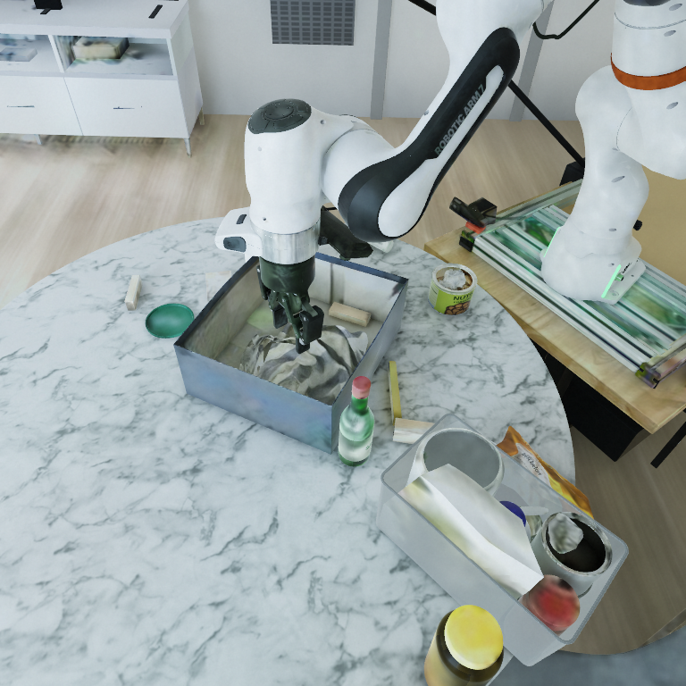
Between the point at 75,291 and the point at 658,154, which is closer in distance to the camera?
the point at 658,154

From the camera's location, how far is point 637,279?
3.718 feet

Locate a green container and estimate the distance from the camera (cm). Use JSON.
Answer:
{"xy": [438, 295], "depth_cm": 104.1}

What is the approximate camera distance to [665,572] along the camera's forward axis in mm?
1488

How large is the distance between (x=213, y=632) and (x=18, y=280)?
78.26 inches

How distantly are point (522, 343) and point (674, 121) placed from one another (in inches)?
16.35

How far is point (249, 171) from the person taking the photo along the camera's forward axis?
0.623 m

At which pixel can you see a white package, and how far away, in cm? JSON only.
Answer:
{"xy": [501, 536], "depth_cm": 54.2}

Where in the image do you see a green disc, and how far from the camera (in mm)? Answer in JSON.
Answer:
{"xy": [179, 320], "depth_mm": 1028}

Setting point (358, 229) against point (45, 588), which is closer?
point (358, 229)

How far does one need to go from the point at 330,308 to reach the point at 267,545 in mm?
454

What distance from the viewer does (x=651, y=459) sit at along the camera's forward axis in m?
1.727

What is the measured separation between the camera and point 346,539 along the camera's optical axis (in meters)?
0.756

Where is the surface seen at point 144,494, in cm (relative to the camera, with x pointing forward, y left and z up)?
(79.1, 28.4, -21.7)

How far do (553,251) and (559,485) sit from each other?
1.723 ft

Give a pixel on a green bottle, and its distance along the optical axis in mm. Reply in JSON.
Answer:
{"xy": [355, 454], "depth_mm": 801}

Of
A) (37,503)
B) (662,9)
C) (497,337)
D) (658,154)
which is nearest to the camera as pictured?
(662,9)

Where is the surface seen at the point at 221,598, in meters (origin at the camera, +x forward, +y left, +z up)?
(0.699, 0.153, -0.322)

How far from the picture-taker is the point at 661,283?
113.1cm

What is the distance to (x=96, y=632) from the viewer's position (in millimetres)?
667

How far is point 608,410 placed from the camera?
154.1 cm
